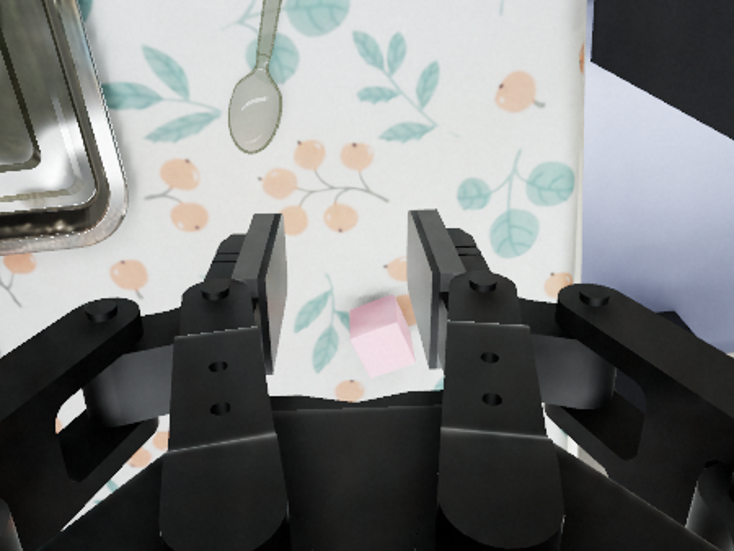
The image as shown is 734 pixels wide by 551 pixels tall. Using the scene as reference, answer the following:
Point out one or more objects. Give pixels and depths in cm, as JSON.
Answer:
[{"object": "pink cube", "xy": [379, 325], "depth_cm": 42.2}, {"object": "spoon", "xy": [255, 114], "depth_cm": 38.5}]

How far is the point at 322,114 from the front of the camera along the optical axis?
15.25 inches

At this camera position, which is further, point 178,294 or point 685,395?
point 178,294

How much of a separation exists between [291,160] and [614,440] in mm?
319

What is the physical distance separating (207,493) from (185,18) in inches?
13.72

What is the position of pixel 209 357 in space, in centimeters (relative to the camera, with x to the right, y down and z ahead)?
(-2.2, 1.1, 8.9)

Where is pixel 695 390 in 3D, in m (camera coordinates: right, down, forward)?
(0.045, 0.016, 0.090)

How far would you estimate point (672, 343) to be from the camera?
101mm

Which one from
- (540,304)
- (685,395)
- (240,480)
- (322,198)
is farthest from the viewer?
(322,198)

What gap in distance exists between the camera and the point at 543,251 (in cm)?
43.7

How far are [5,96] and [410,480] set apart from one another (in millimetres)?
391

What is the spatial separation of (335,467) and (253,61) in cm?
33.2

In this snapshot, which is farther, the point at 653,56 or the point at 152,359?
the point at 653,56

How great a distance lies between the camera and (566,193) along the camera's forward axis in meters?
0.418

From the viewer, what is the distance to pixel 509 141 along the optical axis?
39.9 cm

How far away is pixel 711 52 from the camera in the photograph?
19.47 inches

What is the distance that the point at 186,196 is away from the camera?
1.345ft

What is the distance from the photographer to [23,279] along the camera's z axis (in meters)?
0.435
